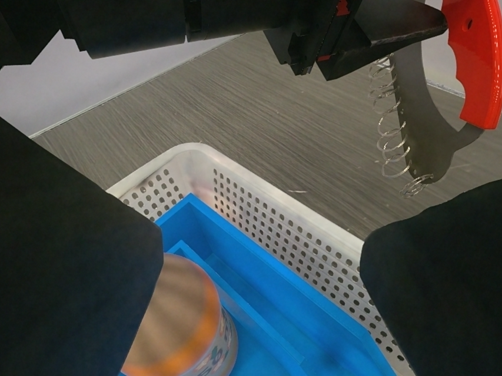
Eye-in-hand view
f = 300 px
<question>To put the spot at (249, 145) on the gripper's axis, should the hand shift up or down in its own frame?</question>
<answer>Down</answer>
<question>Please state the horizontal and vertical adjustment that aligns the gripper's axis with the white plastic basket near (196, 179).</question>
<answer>Left 2.4 inches; down 3.7 inches</answer>
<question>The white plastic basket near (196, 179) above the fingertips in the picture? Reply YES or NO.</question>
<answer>YES</answer>
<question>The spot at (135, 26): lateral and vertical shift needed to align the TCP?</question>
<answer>Left 2.1 inches; up 2.1 inches</answer>
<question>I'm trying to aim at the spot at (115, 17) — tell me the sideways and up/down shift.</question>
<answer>Left 2.4 inches; up 2.2 inches</answer>
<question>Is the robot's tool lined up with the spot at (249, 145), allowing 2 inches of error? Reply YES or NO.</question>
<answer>NO</answer>
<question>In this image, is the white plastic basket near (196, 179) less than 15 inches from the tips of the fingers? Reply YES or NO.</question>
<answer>YES</answer>
